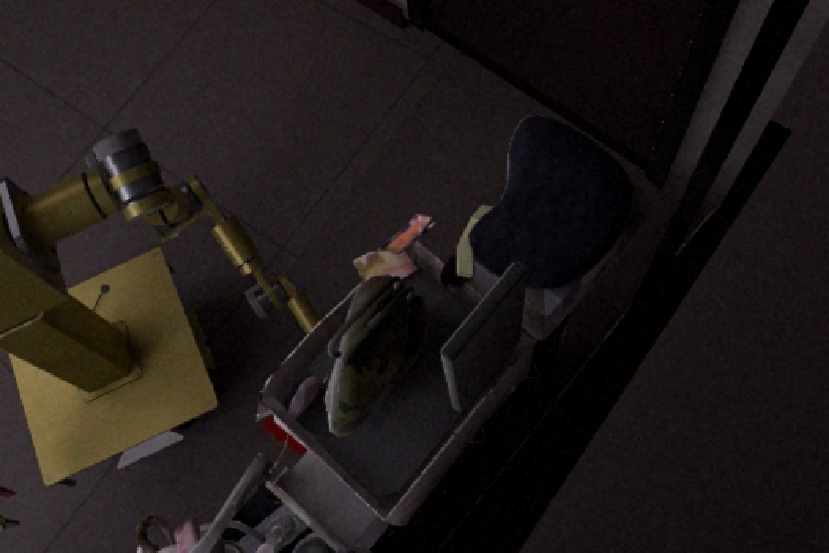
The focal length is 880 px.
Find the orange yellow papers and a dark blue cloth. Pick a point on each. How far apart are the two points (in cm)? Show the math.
Orange yellow papers: at (388, 260), depth ≈ 152.3 cm
Dark blue cloth: at (583, 216), depth ≈ 140.0 cm
Difference across the image ≈ 31.2 cm
Depth difference = 152.3 - 140.0 = 12.3 cm
Total distance = √(difference across the image² + depth difference²) = √(31.2² + 12.3²) = 33.5 cm
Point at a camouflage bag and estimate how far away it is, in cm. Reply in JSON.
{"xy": [366, 369], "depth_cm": 126.9}
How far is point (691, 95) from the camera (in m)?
2.11
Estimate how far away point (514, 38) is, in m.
2.63
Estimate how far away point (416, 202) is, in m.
2.70
